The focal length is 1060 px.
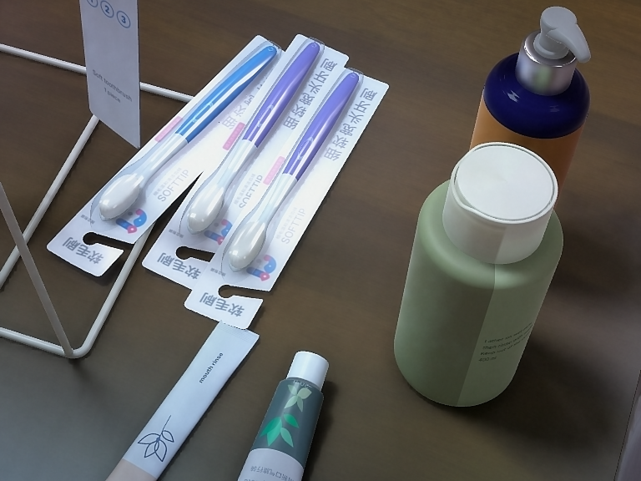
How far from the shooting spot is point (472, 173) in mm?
486

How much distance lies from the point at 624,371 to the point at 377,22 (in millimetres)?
316

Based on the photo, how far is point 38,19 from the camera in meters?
0.75

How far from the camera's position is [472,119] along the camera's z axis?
721 mm

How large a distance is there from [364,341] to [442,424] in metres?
0.07

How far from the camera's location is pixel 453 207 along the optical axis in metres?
0.48

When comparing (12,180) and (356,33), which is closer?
(12,180)

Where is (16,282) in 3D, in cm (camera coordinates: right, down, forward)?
(-17.8, 2.5, 61.9)

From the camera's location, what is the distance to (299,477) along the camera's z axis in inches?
21.54

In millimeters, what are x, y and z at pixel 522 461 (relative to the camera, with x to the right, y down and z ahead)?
(109, 119, 571)

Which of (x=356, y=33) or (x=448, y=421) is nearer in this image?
(x=448, y=421)

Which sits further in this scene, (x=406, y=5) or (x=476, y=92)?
(x=406, y=5)

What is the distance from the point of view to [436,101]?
28.73 inches

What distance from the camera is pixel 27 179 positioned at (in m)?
0.67

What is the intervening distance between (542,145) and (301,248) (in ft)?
0.55

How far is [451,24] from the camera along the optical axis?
778 mm

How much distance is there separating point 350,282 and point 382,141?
4.62 inches
